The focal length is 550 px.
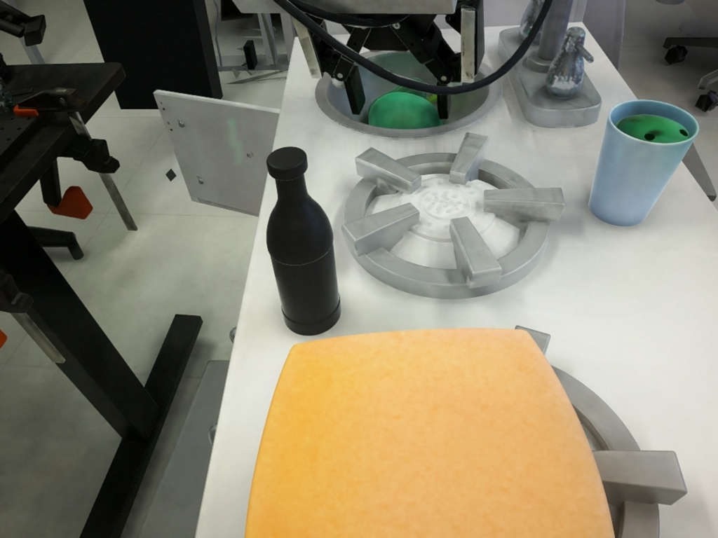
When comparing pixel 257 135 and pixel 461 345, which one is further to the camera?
pixel 257 135

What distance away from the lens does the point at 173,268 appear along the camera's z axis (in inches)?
63.62

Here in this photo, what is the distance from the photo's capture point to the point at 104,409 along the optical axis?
3.421ft

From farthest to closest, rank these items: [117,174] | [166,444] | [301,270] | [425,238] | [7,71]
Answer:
[117,174] → [166,444] → [7,71] → [425,238] → [301,270]

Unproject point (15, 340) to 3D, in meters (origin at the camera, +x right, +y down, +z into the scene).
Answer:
(-0.924, 0.191, 1.465)

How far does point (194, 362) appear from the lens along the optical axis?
137.4 centimetres

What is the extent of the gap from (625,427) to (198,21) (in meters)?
2.15

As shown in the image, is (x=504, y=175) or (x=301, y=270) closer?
(x=301, y=270)

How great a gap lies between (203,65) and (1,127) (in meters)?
1.51

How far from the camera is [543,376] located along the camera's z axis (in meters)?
0.18

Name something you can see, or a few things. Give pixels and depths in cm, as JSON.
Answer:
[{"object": "black bottle", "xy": [308, 250], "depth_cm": 25.6}, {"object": "tap knob", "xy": [571, 73], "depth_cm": 41.6}, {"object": "light blue cup", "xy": [630, 202], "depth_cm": 33.2}]

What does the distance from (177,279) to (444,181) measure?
1.35 metres

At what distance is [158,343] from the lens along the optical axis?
142.4cm

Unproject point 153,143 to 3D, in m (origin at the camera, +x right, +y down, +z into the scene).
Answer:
(-0.793, -0.486, 2.109)

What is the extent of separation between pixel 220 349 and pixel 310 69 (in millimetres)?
1064

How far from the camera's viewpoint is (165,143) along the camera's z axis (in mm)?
2103

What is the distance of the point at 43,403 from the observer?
4.332ft

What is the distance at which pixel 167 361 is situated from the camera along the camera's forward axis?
127.9 centimetres
